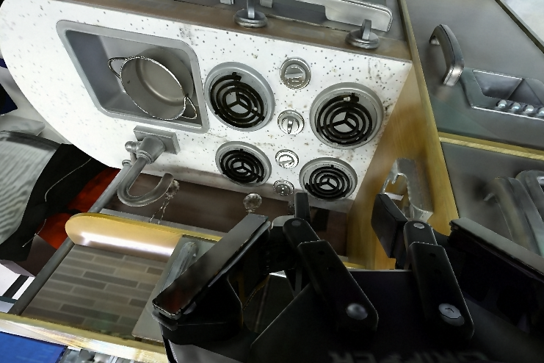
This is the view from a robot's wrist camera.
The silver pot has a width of 0.14m.
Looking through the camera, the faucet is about 0.51m away.
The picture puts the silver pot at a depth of 0.61m.
